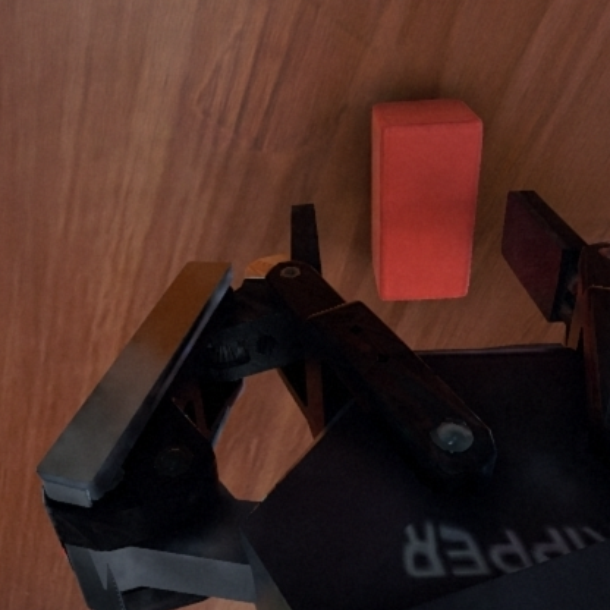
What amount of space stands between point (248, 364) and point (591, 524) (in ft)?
0.24

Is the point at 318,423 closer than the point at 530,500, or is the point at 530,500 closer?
the point at 530,500

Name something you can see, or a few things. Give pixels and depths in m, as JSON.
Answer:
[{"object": "red block", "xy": [406, 175], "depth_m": 0.160}]

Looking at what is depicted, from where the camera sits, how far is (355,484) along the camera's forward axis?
81mm

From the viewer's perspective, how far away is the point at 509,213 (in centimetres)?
16.1

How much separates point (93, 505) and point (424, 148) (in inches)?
4.85

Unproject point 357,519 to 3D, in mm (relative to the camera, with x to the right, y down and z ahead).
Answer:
(7, 28, 76)

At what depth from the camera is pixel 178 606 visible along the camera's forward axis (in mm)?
91

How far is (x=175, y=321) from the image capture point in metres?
0.10

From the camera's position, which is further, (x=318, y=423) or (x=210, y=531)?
(x=318, y=423)

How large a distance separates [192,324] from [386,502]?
0.153ft

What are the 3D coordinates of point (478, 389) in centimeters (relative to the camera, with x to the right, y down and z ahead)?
(2.9, 1.4, 9.5)

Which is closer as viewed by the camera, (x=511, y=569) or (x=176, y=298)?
(x=511, y=569)

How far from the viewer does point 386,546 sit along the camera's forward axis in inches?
2.84

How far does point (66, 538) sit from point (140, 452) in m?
0.01

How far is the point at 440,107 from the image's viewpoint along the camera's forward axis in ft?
0.54

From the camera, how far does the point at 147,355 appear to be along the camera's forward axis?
9.6cm

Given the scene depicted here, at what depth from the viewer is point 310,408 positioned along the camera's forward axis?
118 millimetres
